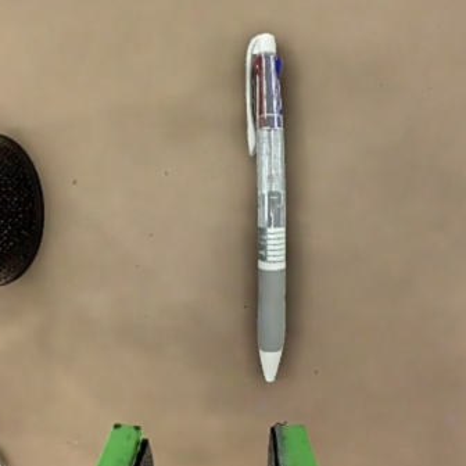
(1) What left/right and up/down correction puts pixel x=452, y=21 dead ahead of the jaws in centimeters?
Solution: right: 10.9 / up: 14.2
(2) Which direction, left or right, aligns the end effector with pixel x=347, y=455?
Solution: right
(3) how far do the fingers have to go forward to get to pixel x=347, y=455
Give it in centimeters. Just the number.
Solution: 5.7
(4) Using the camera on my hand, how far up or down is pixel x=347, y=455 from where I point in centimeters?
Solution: down: 6.8
